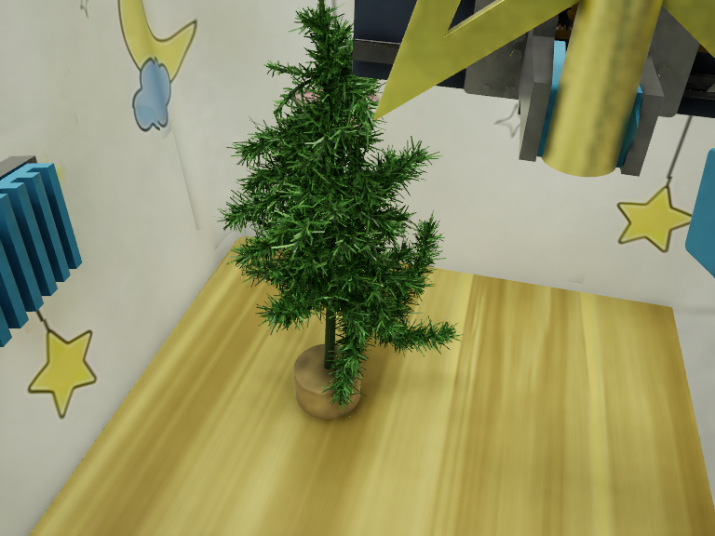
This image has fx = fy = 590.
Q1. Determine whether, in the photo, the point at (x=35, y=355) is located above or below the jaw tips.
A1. below

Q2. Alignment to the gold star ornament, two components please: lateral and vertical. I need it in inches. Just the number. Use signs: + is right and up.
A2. [1.7, 0.4]

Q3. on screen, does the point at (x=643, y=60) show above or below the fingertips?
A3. above

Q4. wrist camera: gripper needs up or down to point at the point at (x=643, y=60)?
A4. up

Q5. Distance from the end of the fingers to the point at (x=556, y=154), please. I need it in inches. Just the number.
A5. 2.2

